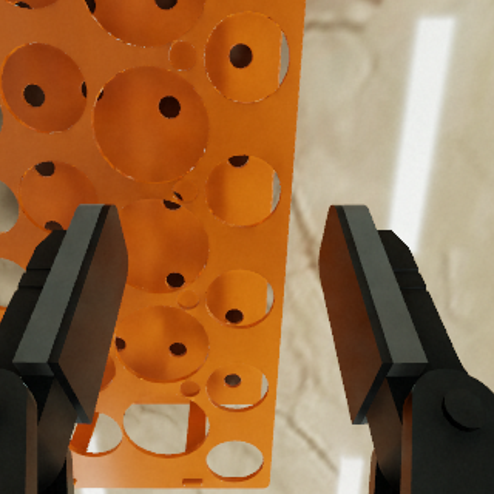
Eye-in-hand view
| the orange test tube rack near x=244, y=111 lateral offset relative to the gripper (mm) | 5 to the right |
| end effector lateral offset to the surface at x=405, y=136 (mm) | 71 to the right |
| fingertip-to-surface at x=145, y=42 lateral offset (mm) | 27 to the left |
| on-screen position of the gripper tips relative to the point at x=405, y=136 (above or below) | below |
